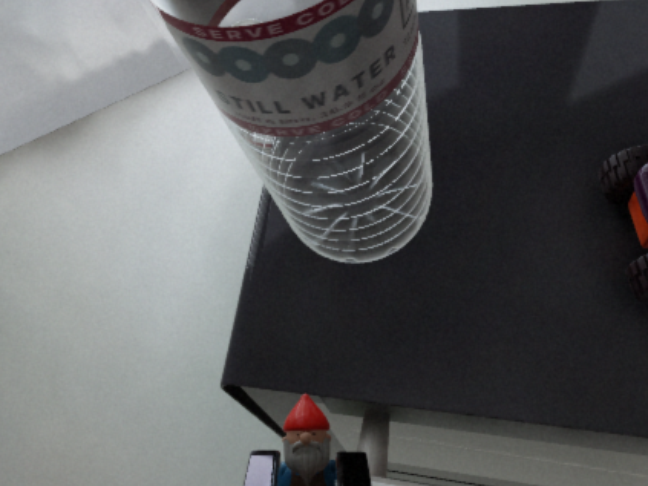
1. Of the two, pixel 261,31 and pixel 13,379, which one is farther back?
Pixel 13,379.
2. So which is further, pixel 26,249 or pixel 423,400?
Pixel 26,249.
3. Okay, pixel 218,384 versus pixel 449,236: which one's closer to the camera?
Pixel 449,236.
